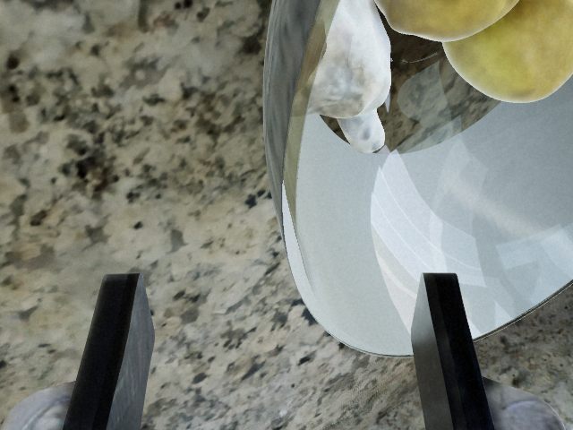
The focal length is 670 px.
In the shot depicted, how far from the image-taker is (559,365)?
1.826 ft

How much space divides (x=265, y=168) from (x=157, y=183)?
55 millimetres

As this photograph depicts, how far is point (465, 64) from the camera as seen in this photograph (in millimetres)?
288

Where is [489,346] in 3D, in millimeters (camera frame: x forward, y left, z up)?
(581, -177, -114)

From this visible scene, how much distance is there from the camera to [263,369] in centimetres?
41.1

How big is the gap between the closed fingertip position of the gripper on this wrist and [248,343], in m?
0.248

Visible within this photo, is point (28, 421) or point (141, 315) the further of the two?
point (141, 315)

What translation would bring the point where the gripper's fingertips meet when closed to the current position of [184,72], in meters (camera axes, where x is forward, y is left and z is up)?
(0.111, 0.038, 0.071)

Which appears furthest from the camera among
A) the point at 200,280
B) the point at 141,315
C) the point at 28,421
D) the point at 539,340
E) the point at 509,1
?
the point at 539,340

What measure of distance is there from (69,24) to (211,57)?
0.058 m

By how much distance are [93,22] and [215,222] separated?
11.6 cm

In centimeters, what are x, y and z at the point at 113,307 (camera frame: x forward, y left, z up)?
(12.7, 3.3, -1.8)

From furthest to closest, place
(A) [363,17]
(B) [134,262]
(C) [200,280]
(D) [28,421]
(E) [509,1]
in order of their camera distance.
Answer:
(C) [200,280] → (B) [134,262] → (E) [509,1] → (A) [363,17] → (D) [28,421]

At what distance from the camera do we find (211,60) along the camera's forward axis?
26.0 centimetres

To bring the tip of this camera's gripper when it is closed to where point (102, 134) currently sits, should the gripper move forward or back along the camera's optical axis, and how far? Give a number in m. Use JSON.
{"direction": "forward", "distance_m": 0.106}

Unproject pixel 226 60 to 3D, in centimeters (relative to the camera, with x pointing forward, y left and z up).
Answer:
(26.4, 2.4, 6.1)

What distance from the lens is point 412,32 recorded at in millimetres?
244

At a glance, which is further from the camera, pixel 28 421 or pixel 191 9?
pixel 191 9

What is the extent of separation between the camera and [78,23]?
222 mm

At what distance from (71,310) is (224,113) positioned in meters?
0.110

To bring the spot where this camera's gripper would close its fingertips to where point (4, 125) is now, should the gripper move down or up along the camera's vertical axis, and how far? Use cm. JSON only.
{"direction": "up", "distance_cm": 4.6}

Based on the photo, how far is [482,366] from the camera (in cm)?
57.1

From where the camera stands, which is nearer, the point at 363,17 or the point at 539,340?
the point at 363,17

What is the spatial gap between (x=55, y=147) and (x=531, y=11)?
19.3 centimetres

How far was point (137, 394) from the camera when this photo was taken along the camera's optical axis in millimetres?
130

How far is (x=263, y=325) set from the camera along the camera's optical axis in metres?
0.384

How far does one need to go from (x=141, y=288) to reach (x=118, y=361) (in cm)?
2.1
